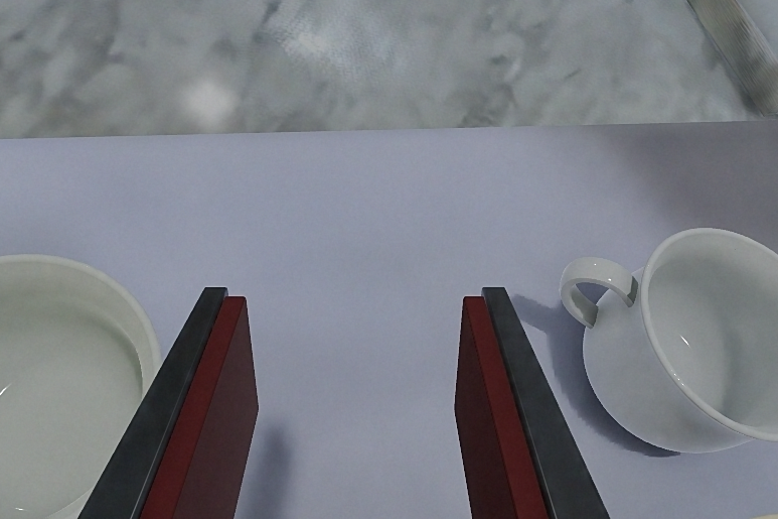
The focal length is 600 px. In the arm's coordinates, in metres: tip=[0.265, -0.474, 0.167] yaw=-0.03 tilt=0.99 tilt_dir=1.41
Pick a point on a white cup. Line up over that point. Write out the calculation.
White cup: pixel (717, 371)
Going straight down, the gripper lands at: (284, 474)
Error right in the image ≈ 0.198 m
Error up in the image ≈ 0.047 m
Image right, in the arm's axes = (cos(yaw), sin(yaw)) = (cos(-0.03), sin(-0.03)) = (1.000, -0.030)
Image up, in the arm's axes = (-sin(yaw), cos(yaw)) = (0.030, 1.000)
Move = error right · image right + error up · image up = 0.198 · (1.000, -0.030) + 0.047 · (0.030, 1.000) = (0.199, 0.041) m
New position = tip + move = (0.265, -0.474) + (0.199, 0.041) = (0.464, -0.433) m
Length of the move = √(0.199² + 0.041²) = 0.203 m
Lined up before the move (within 0.02 m)? 0.203 ≥ 0.02, so no
